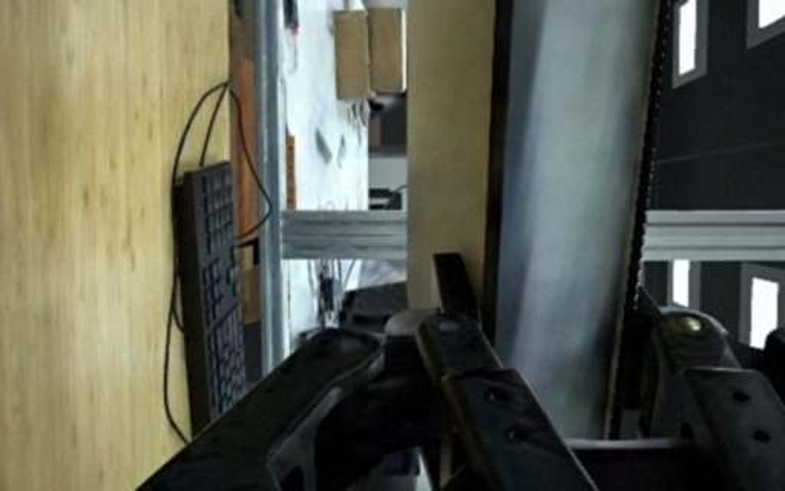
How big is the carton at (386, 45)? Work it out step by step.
Physical span ≈ 18.4 cm
Edges: (385, 7), (388, 91)
Span in pixels = √((388 − 385)² + (91 − 7)²) = 84 px
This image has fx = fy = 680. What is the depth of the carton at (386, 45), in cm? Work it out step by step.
Distance = focal length × physical span / span in pixels = 680 × 18.4 / 84 = 149.0 cm
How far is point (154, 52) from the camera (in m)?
0.565
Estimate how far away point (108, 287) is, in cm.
49.0
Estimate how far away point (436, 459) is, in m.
0.126
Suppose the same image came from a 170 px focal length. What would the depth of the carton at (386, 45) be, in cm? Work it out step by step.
Distance = focal length × physical span / span in pixels = 170 × 18.4 / 84 = 37.2 cm
